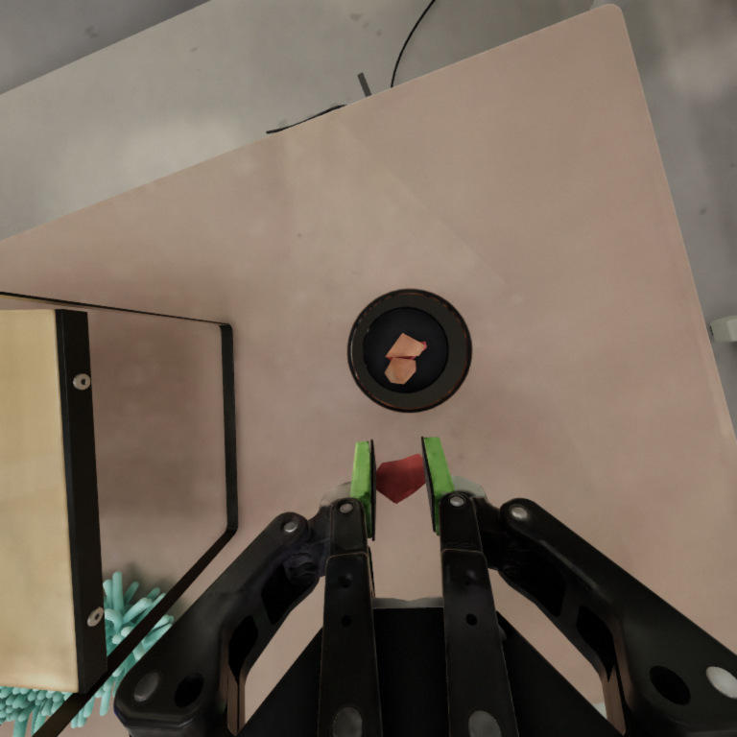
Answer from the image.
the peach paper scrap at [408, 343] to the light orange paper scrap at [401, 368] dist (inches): 0.9
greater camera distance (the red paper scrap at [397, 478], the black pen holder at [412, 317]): black pen holder
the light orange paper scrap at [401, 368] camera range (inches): 11.6
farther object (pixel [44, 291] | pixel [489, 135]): pixel [44, 291]
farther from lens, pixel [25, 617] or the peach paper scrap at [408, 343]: peach paper scrap at [408, 343]
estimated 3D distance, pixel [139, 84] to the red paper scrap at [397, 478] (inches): 67.0
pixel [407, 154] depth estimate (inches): 11.5
